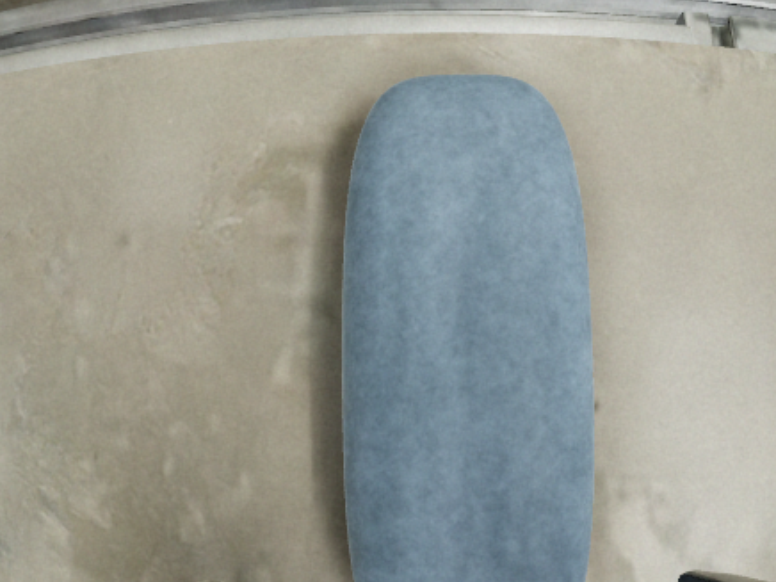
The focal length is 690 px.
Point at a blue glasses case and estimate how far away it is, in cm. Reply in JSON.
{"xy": [497, 246], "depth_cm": 16.3}
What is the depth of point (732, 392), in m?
0.196
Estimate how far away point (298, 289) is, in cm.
20.2
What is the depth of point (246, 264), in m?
0.204
